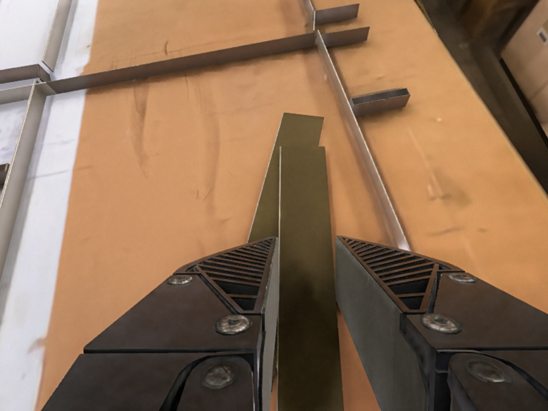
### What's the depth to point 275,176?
13.4 cm

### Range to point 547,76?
119.4 cm

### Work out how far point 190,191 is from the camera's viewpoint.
13.8 cm

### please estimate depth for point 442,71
15.5 cm

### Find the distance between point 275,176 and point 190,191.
4.4 cm

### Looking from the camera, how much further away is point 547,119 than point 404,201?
108.4 cm

